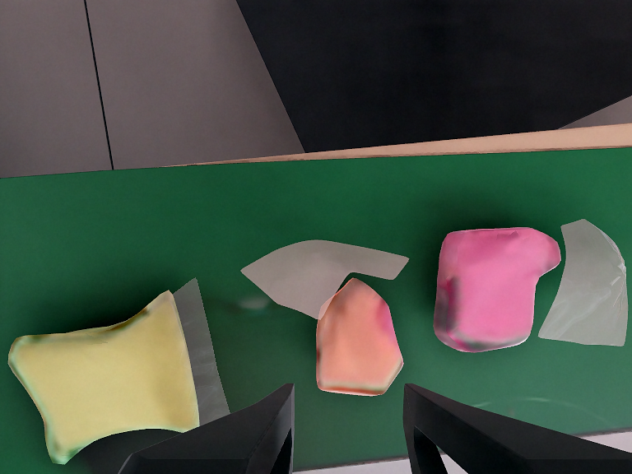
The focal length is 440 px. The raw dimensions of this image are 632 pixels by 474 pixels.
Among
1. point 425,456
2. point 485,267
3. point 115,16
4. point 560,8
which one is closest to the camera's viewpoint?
point 425,456

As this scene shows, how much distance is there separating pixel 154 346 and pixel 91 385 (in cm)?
2.8

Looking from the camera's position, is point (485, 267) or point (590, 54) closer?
point (485, 267)

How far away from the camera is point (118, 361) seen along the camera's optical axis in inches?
6.43

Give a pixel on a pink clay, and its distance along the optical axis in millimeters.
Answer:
[500, 312], 160 millimeters

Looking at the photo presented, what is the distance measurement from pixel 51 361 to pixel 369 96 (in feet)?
1.878

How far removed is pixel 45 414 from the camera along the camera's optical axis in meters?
0.168

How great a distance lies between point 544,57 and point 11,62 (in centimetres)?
96.8

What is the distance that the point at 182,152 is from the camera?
909 mm

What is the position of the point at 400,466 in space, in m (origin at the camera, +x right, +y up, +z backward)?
(0.037, -0.101, -0.195)

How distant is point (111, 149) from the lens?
0.907 m

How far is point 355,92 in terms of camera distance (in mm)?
647

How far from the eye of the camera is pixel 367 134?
2.156ft

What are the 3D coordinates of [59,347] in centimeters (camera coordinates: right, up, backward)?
(-9.6, -4.2, -16.6)

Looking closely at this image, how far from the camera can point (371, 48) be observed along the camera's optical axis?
25.09 inches

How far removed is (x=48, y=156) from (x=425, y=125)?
75.5 cm

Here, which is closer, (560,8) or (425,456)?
(425,456)

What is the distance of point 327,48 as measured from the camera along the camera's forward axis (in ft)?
2.090
